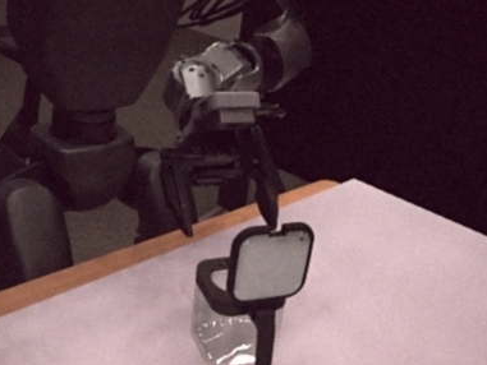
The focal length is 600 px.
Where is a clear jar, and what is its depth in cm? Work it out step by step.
Pixel: (231, 305)
Opposite edges: (195, 282), (284, 301)
Size in pixels = sqrt((284 - 195)^2 + (301 - 282)^2) = 91 px
True size: about 8.6 cm
Distance = focal length * true size / size in pixels = 600 * 8.6 / 91 = 56.7 cm
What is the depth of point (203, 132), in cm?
59.2
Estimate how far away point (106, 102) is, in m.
0.780
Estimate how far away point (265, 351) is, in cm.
52.9
